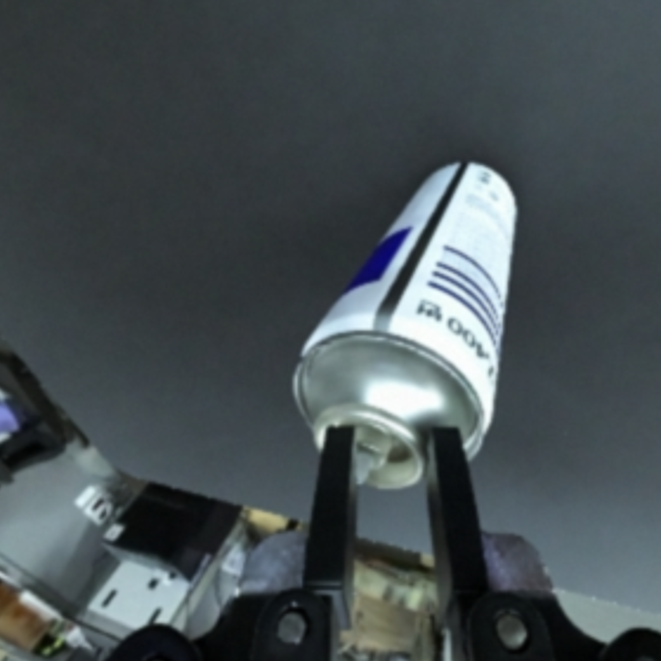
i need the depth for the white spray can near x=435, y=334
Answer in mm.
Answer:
97 mm
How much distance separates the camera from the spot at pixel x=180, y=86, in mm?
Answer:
265 mm
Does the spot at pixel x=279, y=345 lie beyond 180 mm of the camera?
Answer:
yes
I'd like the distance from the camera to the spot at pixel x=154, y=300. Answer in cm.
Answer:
40.3 cm
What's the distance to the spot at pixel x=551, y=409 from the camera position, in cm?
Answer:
28.8 cm
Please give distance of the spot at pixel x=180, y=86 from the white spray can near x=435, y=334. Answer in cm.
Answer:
25.4 cm
